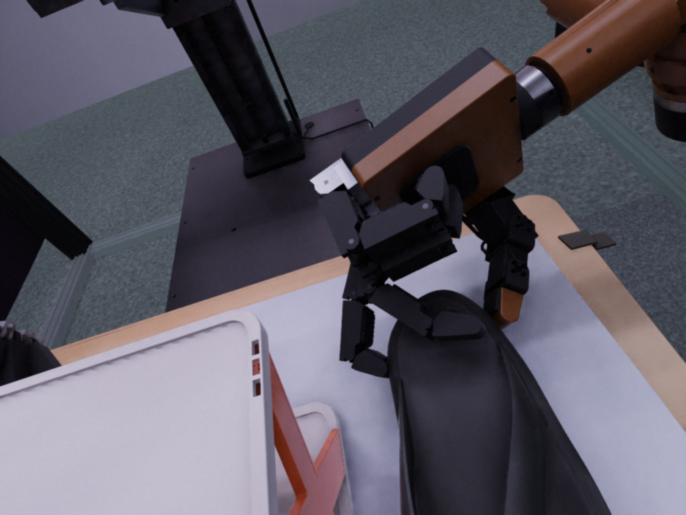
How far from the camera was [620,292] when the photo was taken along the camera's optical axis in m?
0.413

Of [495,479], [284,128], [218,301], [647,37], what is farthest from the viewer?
[284,128]

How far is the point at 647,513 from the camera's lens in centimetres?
29.0

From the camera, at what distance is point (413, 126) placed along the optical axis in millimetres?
277

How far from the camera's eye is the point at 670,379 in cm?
35.4

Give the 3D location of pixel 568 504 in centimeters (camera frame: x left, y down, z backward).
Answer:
(-12.8, 14.0, -24.1)

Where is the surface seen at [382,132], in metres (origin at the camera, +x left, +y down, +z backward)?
(-0.026, -0.084, -0.285)

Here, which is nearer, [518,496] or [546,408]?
[518,496]

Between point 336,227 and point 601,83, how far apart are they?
0.212 metres

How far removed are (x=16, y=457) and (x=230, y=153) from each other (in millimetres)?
1070

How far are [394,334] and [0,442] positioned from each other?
27.6 centimetres

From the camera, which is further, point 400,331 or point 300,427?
point 300,427

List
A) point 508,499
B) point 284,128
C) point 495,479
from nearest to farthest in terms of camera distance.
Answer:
point 508,499
point 495,479
point 284,128

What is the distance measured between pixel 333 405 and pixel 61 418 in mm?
220

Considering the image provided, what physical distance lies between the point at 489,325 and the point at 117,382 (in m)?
0.263

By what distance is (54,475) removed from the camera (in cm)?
24.1

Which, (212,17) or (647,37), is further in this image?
(212,17)

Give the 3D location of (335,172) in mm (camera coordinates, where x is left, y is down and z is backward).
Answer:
(5, -60, -299)

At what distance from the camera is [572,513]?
0.239 m

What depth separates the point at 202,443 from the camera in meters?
0.227

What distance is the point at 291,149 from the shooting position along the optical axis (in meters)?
1.126

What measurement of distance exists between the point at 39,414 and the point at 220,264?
2.208 feet

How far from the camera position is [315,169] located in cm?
106.1
